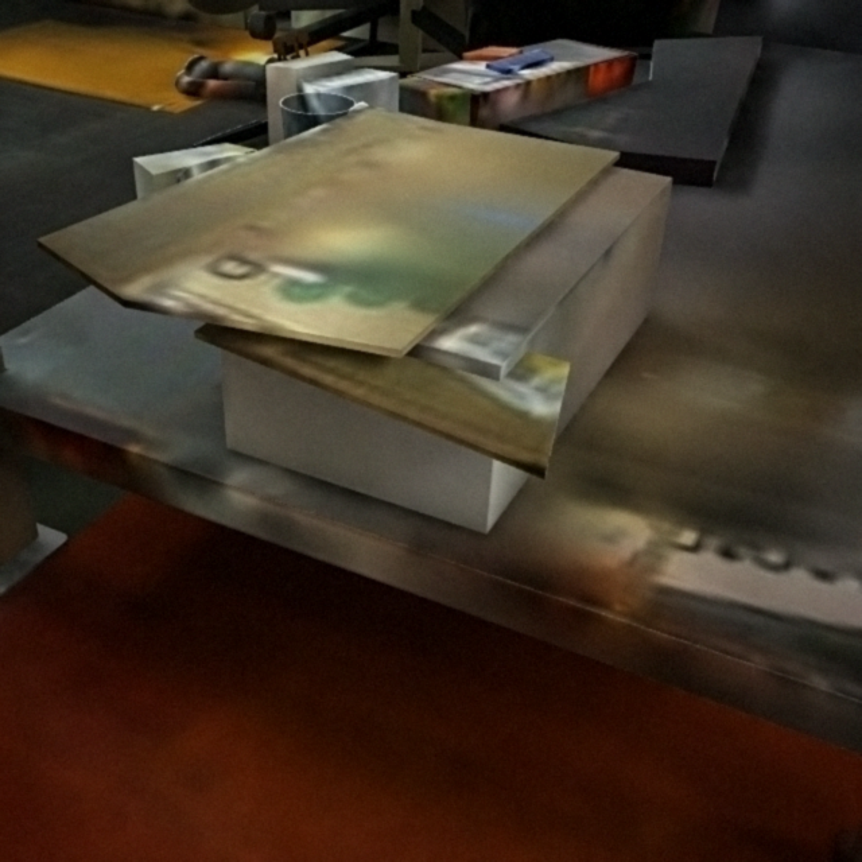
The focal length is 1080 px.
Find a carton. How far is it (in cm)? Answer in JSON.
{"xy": [476, 352], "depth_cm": 58.5}
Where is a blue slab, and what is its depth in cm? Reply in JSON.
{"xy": [523, 58], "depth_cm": 129.8}
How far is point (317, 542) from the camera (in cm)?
65.9
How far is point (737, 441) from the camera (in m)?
0.735
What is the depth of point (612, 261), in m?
0.731
